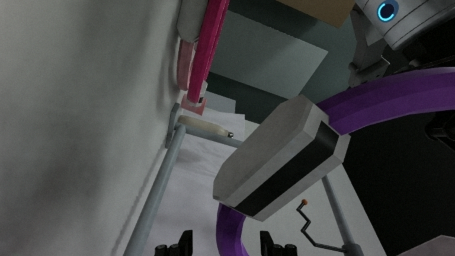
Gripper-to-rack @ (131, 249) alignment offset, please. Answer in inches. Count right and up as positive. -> (-5.9, -3.1)
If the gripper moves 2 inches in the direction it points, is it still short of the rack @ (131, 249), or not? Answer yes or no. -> yes
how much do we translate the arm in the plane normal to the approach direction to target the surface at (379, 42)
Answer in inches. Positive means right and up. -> (7.4, 8.1)
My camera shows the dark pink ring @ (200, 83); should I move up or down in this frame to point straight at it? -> up
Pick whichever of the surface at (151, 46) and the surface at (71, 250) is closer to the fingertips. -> surface at (71, 250)
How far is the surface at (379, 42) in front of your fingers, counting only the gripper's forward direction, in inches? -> 1.6
